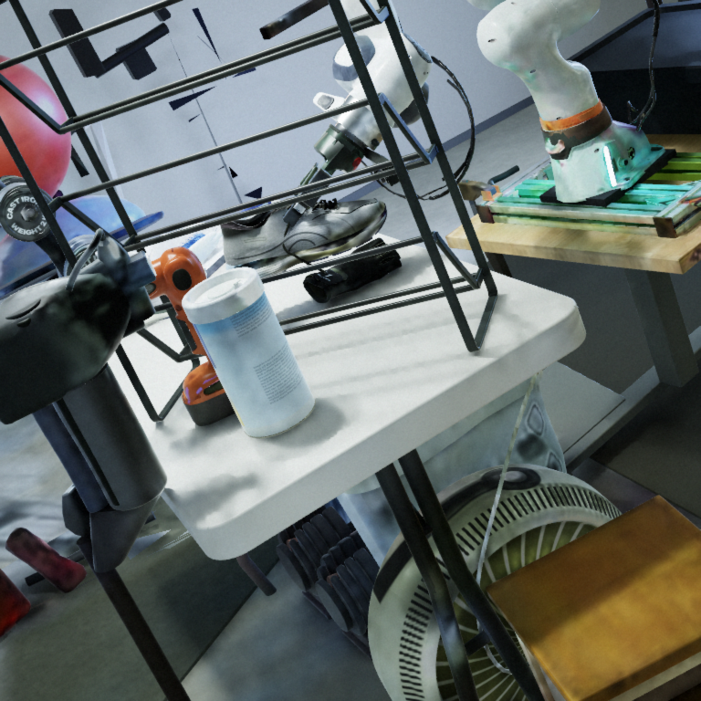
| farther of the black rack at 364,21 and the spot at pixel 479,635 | the spot at pixel 479,635 |
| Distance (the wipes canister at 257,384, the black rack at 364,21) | 0.50 m |
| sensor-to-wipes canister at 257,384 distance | 1.60 m |
